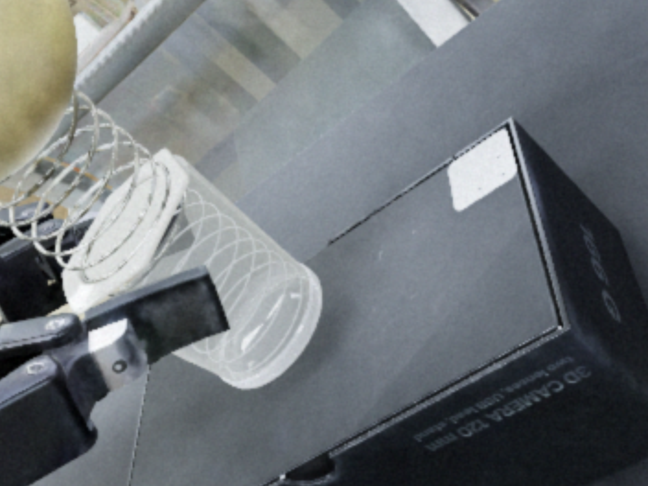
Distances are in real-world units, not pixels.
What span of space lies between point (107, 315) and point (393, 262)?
104 millimetres

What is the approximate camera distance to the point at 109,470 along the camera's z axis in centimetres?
53.3

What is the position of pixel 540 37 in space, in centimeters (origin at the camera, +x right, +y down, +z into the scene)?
(11.5, -10.9, 46.3)

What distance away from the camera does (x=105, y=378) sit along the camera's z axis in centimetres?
25.0

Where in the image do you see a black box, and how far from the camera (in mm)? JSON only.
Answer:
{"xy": [521, 433], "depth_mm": 273}

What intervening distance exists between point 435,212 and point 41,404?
14.8 cm

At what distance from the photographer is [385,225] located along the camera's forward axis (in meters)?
0.33

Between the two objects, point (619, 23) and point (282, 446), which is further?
point (619, 23)

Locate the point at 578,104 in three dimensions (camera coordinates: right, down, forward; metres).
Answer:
(0.120, -0.065, 0.411)

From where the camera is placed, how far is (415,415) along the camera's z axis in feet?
0.87

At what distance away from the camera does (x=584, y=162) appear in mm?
386

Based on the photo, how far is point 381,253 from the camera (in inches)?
12.63

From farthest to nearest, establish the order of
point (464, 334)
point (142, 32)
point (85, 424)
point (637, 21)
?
point (142, 32)
point (637, 21)
point (464, 334)
point (85, 424)

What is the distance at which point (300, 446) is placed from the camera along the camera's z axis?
0.29 m

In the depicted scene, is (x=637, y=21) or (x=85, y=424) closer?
(x=85, y=424)

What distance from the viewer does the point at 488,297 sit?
0.880 feet

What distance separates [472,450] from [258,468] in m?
0.07

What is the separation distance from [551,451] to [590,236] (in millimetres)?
77
